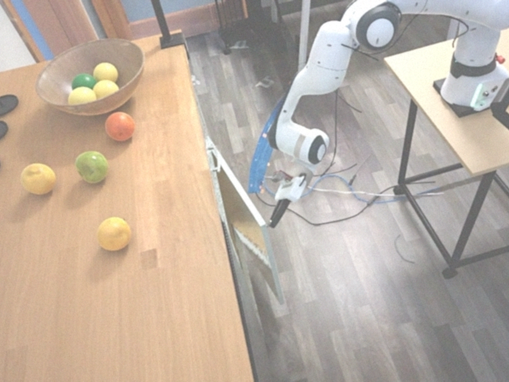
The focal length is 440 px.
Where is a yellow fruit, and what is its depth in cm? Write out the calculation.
Location: (117, 231)
Edges: (113, 217), (113, 250)
Span in the image = 250 − 217 = 33 px
Physical span ≈ 7.7 cm
Depth = focal length × physical span ÷ span in the image = 440 × 7.7 ÷ 33 = 102.7 cm
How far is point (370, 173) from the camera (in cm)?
229.9
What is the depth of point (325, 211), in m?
2.181
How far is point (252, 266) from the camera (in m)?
2.030
